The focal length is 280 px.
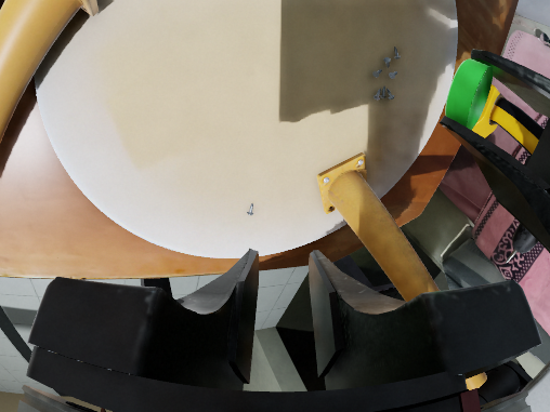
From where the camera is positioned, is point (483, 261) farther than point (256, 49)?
Yes

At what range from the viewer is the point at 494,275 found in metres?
0.64

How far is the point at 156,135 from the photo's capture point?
7.71 inches

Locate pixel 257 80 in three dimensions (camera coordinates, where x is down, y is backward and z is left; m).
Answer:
(-0.098, -0.201, 0.014)

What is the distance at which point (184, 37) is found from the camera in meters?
0.16

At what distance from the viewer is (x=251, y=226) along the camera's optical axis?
29.7cm

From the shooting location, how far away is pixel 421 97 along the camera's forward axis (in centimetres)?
27.9

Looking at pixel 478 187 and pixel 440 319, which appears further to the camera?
pixel 478 187

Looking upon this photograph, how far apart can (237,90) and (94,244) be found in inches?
8.26

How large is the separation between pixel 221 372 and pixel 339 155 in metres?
0.25

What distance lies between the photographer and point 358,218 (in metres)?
0.28

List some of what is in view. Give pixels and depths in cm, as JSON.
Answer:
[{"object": "green bottle cap", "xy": [476, 87], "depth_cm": 8.2}]

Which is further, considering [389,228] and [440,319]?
[389,228]

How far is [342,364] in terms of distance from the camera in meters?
0.07

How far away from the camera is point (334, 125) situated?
0.845ft

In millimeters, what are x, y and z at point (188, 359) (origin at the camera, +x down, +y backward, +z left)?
(27, -42, 15)

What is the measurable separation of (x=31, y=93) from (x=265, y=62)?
0.19 metres

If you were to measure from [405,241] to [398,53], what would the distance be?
0.623ft
